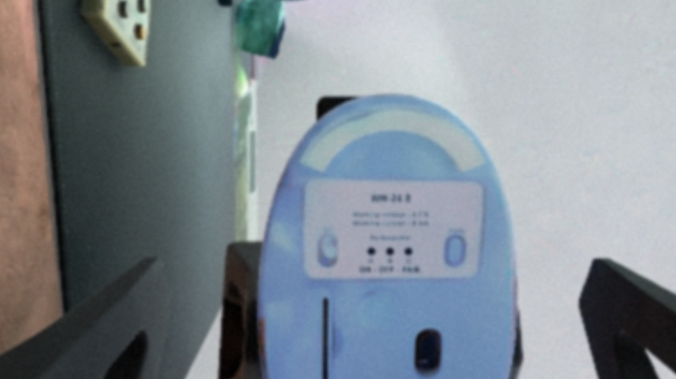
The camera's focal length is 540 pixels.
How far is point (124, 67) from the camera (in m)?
0.29
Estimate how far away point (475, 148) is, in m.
0.12
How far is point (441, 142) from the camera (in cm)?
11.8
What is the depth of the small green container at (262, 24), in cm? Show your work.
Actual size ≈ 6.1 cm
Endpoints: (235, 17), (285, 30)
Apparent size = √((285 - 235)² + (30 - 17)²) = 52 px
Depth = focal length × actual size / apparent size = 540 × 6.1 / 52 = 63.3 cm
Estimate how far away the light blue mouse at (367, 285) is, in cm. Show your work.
Actual size ≈ 5.9 cm
Endpoints: (259, 285), (517, 285)
Apparent size = 517 - 259 = 258 px
Depth = focal length × actual size / apparent size = 540 × 5.9 / 258 = 12.3 cm
